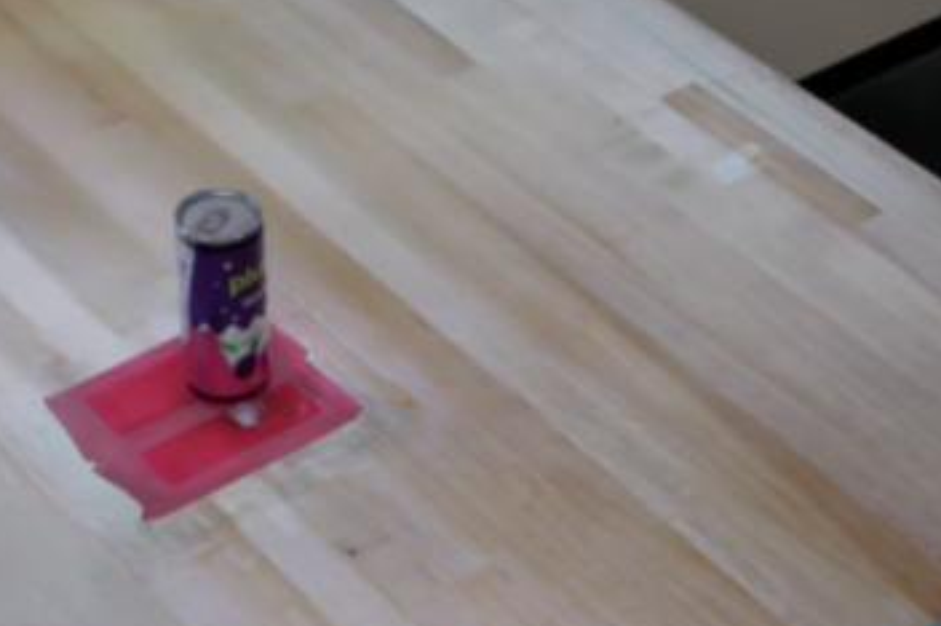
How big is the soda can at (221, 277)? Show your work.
Physical size ≈ 14.0 cm
Endpoints: (216, 187), (229, 411)
Apparent size = √((229 − 216)² + (411 − 187)²) = 224 px
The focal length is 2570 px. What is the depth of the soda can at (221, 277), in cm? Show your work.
Distance = focal length × physical size ÷ apparent size = 2570 × 14.0 ÷ 224 = 160.6 cm
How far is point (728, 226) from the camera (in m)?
1.690
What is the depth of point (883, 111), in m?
3.017
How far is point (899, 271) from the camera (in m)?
1.651
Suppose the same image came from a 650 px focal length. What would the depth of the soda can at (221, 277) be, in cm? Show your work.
Distance = focal length × physical size ÷ apparent size = 650 × 14.0 ÷ 224 = 40.6 cm
